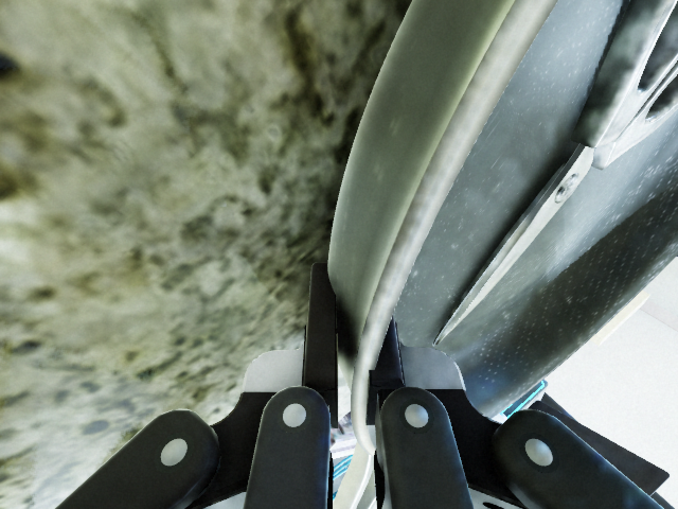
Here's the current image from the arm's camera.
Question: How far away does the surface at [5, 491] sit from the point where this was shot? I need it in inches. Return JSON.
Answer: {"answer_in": 3.6}

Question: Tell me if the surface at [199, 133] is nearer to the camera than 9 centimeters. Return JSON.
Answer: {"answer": true}

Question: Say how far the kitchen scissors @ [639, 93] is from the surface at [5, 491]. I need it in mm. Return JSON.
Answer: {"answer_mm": 239}

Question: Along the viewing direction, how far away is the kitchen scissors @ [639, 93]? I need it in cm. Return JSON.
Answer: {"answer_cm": 12.3}

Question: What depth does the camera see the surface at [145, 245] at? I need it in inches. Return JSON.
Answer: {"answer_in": 2.9}

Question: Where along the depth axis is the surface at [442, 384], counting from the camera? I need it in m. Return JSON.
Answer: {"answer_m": 0.066}

